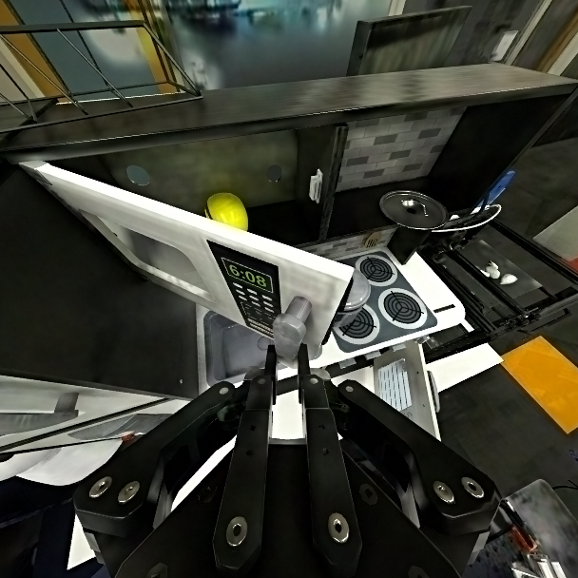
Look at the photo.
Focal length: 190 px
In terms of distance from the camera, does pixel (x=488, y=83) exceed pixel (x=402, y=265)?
No
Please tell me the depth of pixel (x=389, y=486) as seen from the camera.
Depth: 870 millimeters.
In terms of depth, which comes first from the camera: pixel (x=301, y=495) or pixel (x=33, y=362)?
Closer: pixel (x=301, y=495)
